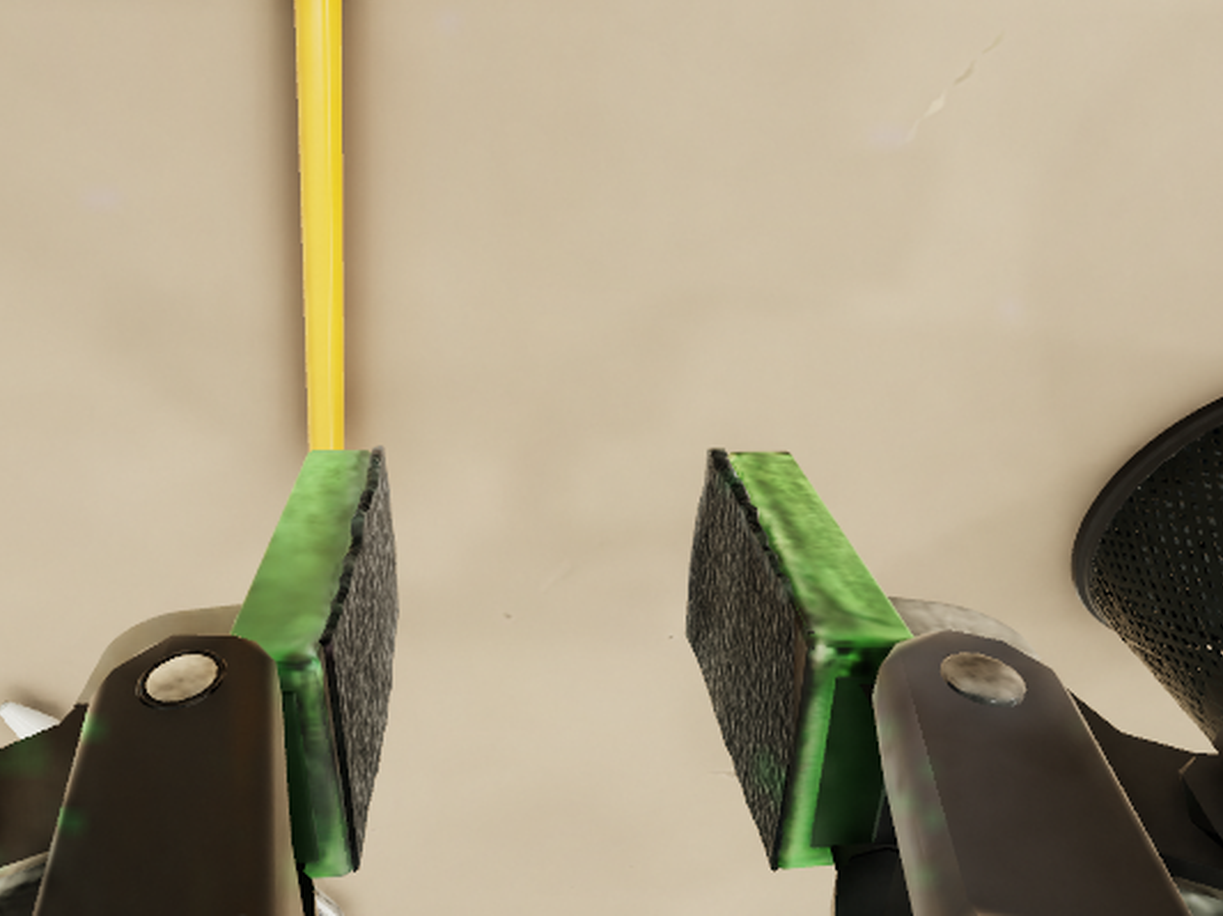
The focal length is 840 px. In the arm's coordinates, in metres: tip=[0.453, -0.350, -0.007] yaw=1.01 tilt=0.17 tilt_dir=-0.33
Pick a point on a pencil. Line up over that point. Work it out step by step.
Pencil: pixel (320, 21)
Where the gripper would land: (510, 277)
Offset right in the picture ≈ -0.030 m
Offset up in the picture ≈ 0.046 m
Picture right, in the arm's axes = (cos(yaw), sin(yaw)) = (cos(1.01), sin(1.01)) = (0.532, 0.847)
Picture up, in the arm's axes = (-sin(yaw), cos(yaw)) = (-0.847, 0.532)
Move = offset right × picture right + offset up × picture up = -0.030 × (0.532, 0.847) + 0.046 × (-0.847, 0.532) = (-0.055, -0.001) m
New position = tip + move = (0.453, -0.350) + (-0.055, -0.001) = (0.398, -0.351) m
Length of the move = √((-0.055)² + (-0.001)²) = 0.055 m
Already lined up (within 0.02 m)? 0.055 ≥ 0.02, so no
